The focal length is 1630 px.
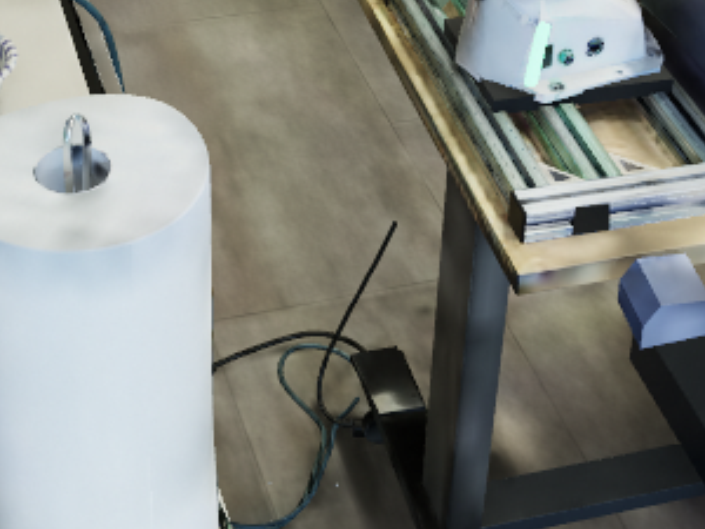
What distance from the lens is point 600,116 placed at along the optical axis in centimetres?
175.7

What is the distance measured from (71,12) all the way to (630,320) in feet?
2.268

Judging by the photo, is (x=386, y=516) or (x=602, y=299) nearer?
(x=386, y=516)

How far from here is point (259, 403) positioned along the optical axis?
2.469 meters

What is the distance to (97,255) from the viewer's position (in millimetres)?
839

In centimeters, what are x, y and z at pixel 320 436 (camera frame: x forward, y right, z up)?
(241.8, -4.7, -25.4)

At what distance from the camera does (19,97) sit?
5.036 ft

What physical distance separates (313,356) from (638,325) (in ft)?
3.537

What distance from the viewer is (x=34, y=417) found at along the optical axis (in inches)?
35.88

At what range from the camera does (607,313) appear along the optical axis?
265.9 cm

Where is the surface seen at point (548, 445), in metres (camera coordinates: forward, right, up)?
(2.417, 0.291, -0.269)

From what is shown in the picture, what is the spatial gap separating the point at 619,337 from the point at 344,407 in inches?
18.72

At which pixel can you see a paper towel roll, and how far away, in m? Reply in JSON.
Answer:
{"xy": [97, 346], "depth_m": 0.877}

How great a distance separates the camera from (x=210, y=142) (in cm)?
300.9

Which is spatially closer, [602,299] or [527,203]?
[527,203]

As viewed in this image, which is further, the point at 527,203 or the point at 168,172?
the point at 527,203

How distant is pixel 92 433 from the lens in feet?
3.002

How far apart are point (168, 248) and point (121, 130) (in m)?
0.091
